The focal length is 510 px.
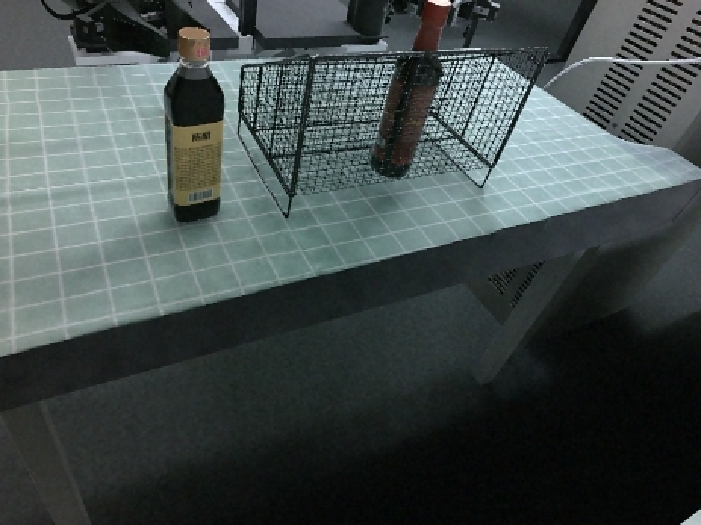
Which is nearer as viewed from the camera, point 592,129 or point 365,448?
point 592,129

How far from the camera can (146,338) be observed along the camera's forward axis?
0.559 metres

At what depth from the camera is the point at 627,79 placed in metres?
1.171

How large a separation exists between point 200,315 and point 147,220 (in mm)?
161

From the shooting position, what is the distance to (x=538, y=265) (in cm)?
150.3

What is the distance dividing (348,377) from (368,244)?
0.810m

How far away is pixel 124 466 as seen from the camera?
113.9cm

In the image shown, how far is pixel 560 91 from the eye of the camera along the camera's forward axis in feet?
4.276

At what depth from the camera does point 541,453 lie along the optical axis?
1402mm

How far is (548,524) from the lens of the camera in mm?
1275

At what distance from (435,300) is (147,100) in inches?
45.08

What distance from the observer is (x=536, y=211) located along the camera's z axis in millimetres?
838

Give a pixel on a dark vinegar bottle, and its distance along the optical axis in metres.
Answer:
[185,112], 0.535 metres

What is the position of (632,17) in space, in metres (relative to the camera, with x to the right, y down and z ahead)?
(0.610, -0.537, 1.117)

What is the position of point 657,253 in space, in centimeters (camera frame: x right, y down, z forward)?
(92.4, -3.3, 160.5)

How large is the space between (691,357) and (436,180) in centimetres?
141.7

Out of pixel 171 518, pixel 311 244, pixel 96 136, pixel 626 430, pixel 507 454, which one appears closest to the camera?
pixel 311 244

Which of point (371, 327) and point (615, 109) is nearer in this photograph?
point (615, 109)

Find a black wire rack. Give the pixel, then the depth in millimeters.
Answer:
(302,118), 582 millimeters
